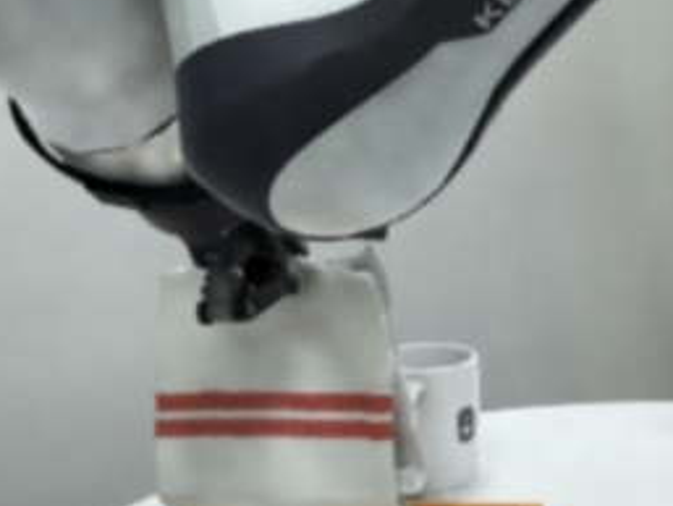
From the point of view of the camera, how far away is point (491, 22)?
370 mm

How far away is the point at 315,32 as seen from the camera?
379 mm

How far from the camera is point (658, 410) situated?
115.0cm

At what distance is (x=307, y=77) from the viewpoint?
0.378 meters

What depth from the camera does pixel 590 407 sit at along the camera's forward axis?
1170 mm

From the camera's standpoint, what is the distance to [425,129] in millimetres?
395

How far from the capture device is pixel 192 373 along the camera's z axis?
752 mm

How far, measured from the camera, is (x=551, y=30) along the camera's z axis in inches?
15.14
